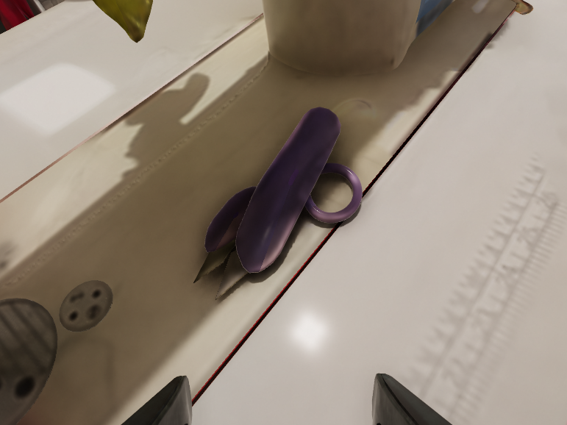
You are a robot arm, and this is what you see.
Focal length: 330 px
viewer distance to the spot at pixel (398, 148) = 20.1 cm
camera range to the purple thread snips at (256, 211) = 16.2 cm
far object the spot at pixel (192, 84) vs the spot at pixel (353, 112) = the spot at pixel (192, 84)
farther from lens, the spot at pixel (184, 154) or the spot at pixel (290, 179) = the spot at pixel (184, 154)
